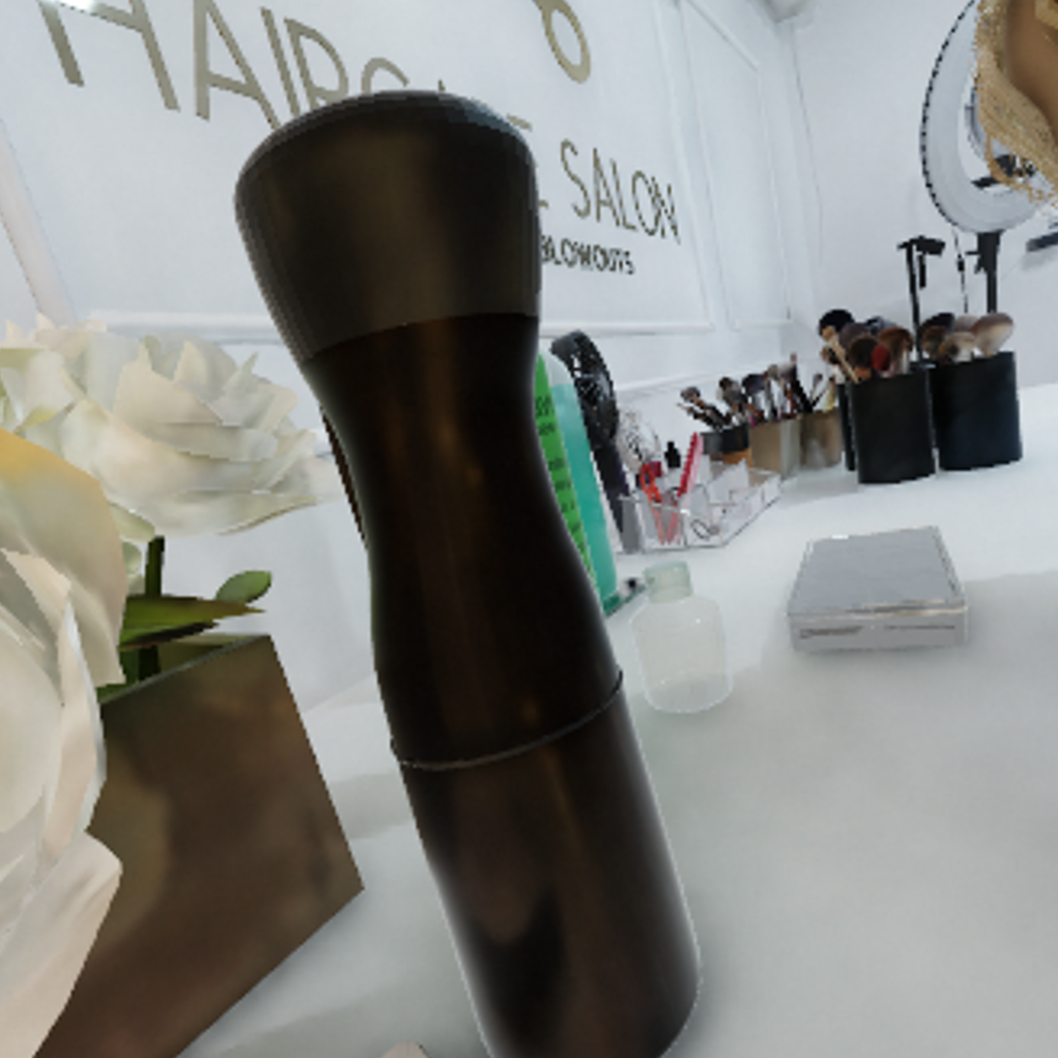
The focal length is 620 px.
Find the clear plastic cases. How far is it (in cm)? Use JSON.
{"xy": [914, 582], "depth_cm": 30.0}
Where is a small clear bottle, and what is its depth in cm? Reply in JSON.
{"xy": [695, 643], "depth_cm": 25.7}
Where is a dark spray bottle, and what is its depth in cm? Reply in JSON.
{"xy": [578, 937], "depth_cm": 11.6}
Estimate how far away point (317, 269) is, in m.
0.093
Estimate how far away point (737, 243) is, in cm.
141.7
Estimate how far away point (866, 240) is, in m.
1.874
